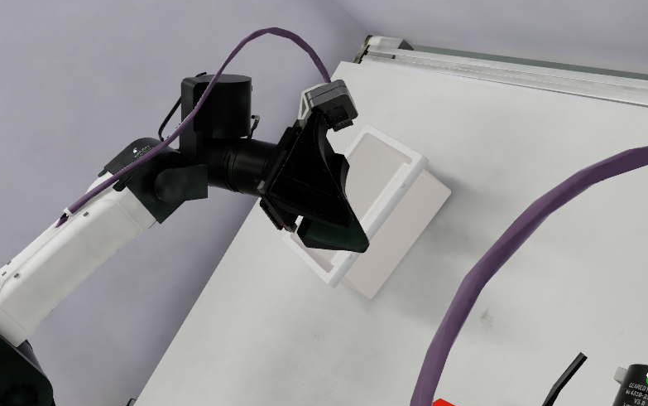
[request] Quick one: depth of point <420, 311>, in centimeters? No need to be exact. Tell me briefly.
[reply] Looking through the camera, point <420, 311> is about 87cm away.
[request] How far is point <519, 208> from me, looking through this camera, in centimeters? No need to be exact. Tell me briefly.
[reply] The camera sees point <519, 208> at a depth of 85cm.
[request] Tell which is farther away: point <184, 248> or point <23, 46>. Answer in a sentence.
[reply] In terms of distance to the camera, between point <184, 248> and point <23, 46> the larger belongs to point <184, 248>.
